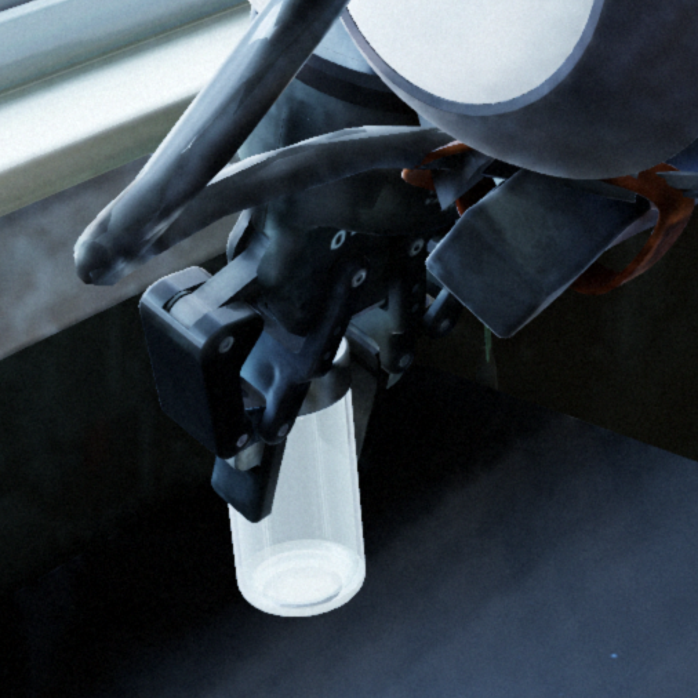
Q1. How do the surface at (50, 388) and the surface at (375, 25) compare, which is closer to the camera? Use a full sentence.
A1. Of the surface at (50, 388) and the surface at (375, 25), nearest the camera position is the surface at (375, 25).

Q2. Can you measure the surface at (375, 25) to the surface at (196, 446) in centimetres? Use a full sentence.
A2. Taking depth into account, the surface at (375, 25) and the surface at (196, 446) are 52.9 cm apart.

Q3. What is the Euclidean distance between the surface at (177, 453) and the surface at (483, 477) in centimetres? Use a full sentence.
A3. The surface at (177, 453) and the surface at (483, 477) are 13.2 cm apart.

